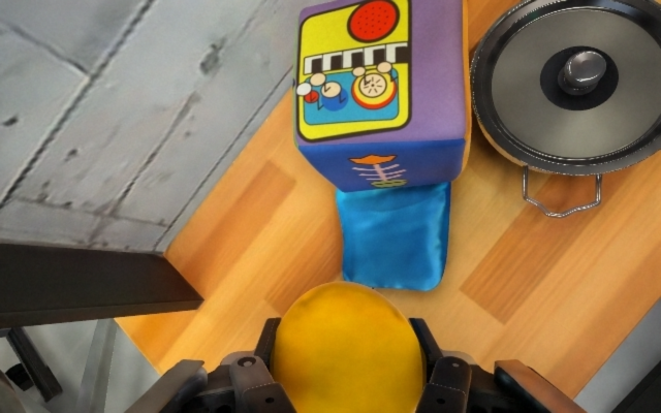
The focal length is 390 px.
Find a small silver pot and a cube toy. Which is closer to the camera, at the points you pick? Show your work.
Small silver pot: pixel (598, 194), depth ≈ 19.0 cm
Cube toy: pixel (397, 188), depth ≈ 23.7 cm
Compare the depths: 19.0 < 23.7
Answer: small silver pot
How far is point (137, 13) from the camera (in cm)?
16.6
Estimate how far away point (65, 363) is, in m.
1.002
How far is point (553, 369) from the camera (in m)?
0.207
